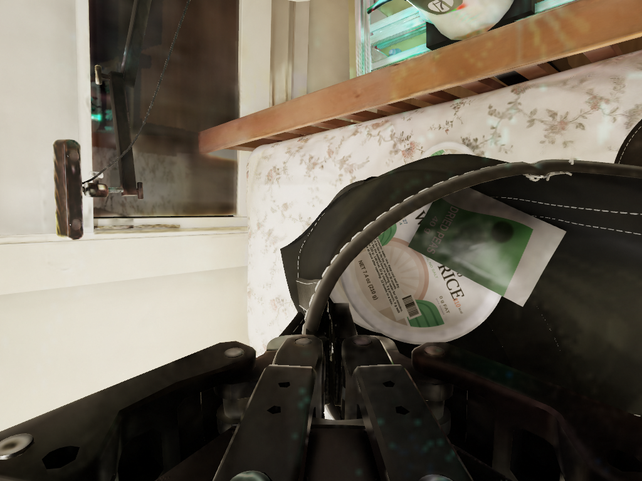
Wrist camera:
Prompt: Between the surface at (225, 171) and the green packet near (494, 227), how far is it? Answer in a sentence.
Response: Between the green packet near (494, 227) and the surface at (225, 171), the distance is 118.6 centimeters.

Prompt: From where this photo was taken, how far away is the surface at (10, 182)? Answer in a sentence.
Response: The picture puts the surface at (10, 182) at a depth of 92.0 centimeters.

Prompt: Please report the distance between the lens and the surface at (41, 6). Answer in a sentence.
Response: The distance between the lens and the surface at (41, 6) is 92.6 centimeters.

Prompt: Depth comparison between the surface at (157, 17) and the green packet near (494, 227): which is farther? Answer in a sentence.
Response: Measured from the camera, the farther of the surface at (157, 17) and the green packet near (494, 227) is the surface at (157, 17).

